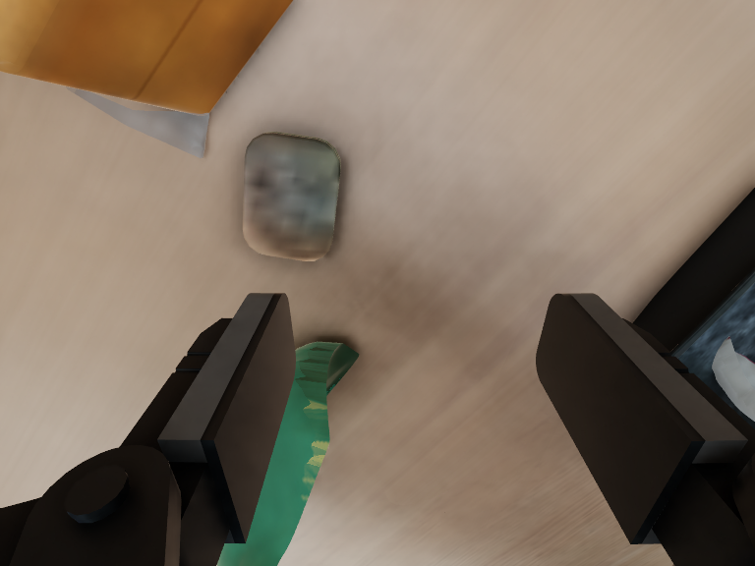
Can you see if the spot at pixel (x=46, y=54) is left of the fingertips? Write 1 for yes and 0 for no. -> 1
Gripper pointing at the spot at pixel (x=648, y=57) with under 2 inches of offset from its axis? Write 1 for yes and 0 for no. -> 0
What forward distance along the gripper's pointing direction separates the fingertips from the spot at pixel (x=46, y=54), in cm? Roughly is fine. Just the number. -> 4
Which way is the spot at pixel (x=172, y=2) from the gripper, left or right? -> left
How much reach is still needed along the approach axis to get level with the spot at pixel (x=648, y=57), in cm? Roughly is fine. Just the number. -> 12
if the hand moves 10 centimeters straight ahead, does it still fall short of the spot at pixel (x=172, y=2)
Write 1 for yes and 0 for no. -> 0
